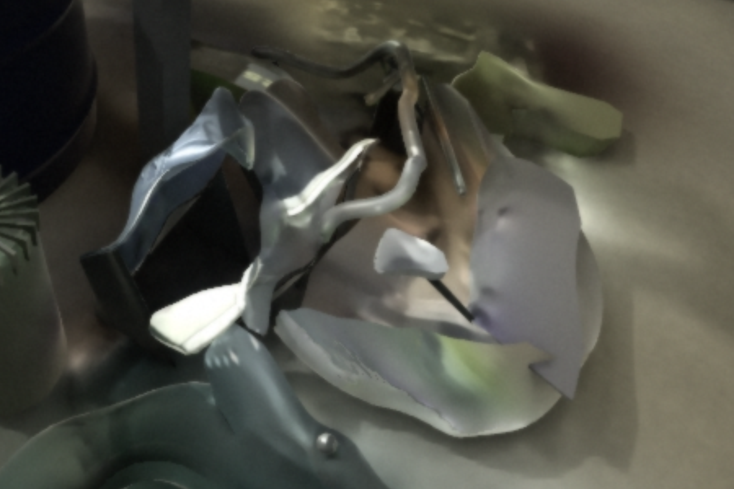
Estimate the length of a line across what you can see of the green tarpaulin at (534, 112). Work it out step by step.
True size ≈ 28.6 cm
Endpoints: (460, 73), (603, 149)
Size in pixels = sqrt((603 - 460)^2 + (149 - 73)^2) = 162 px
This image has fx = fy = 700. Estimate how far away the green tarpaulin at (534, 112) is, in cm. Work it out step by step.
Depth = focal length * true size / size in pixels = 700 * 28.6 / 162 = 123.6 cm
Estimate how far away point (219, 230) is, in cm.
97.8
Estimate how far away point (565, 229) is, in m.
0.921
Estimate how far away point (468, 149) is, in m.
1.093
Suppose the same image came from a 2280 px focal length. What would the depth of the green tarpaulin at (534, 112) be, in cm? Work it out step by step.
Depth = focal length * true size / size in pixels = 2280 * 28.6 / 162 = 402.5 cm
